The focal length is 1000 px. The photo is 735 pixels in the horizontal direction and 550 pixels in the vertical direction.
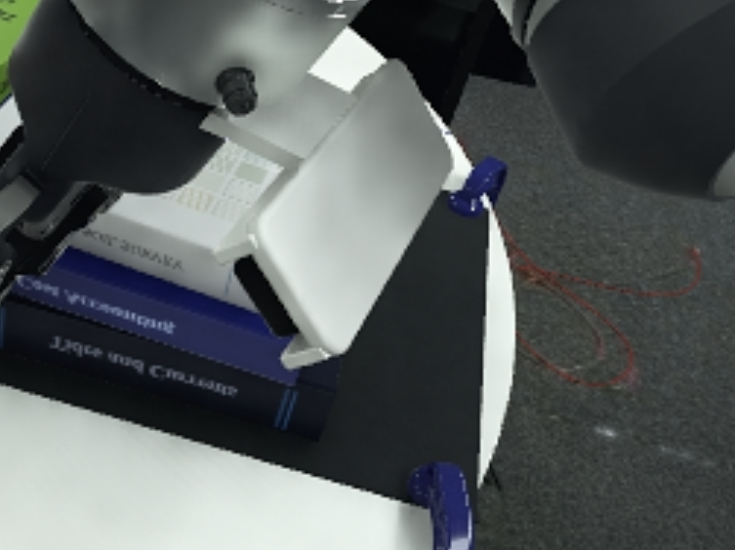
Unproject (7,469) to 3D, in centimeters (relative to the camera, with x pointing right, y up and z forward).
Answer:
(-20.5, -11.1, 54.5)

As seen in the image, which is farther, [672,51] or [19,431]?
[19,431]

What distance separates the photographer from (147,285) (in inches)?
22.69

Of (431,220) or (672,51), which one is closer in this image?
(672,51)

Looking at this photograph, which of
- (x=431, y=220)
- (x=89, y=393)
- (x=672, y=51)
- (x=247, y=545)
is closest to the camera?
(x=672, y=51)

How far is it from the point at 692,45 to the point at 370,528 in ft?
1.332

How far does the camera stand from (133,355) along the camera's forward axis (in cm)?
59.5

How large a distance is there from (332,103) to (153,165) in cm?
6.1

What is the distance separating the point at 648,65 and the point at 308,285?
100 millimetres

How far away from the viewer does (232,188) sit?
0.610 meters

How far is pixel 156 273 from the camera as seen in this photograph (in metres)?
0.580

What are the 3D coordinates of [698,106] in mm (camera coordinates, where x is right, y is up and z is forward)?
(78, 40, 254)

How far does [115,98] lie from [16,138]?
67 mm

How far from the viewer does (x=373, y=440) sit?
64.2 cm

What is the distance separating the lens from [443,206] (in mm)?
879

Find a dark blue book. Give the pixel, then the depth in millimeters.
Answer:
(95, 340), 591 millimeters

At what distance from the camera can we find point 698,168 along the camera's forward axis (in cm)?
26.9

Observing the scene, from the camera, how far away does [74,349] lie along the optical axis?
1.959 ft
